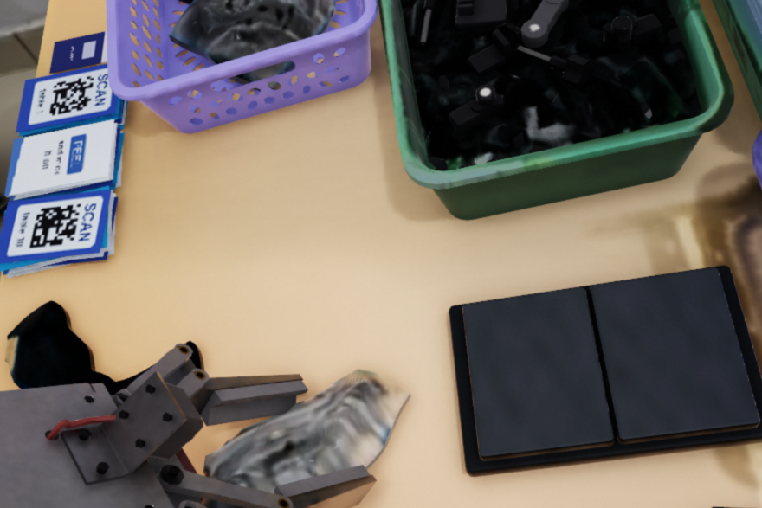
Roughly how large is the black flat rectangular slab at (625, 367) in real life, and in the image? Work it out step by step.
True size ≈ 15.7 cm
Endpoints: (456, 388), (755, 352)
Size in pixels = √((755 − 456)² + (388 − 352)²) = 301 px
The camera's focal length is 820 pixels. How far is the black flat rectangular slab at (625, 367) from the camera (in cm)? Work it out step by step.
Depth = focal length × true size / size in pixels = 820 × 15.7 / 301 = 42.8 cm
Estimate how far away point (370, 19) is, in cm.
51.4
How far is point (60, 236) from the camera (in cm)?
55.2
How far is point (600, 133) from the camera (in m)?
0.456
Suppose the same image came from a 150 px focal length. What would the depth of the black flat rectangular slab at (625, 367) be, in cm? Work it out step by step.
Depth = focal length × true size / size in pixels = 150 × 15.7 / 301 = 7.8 cm
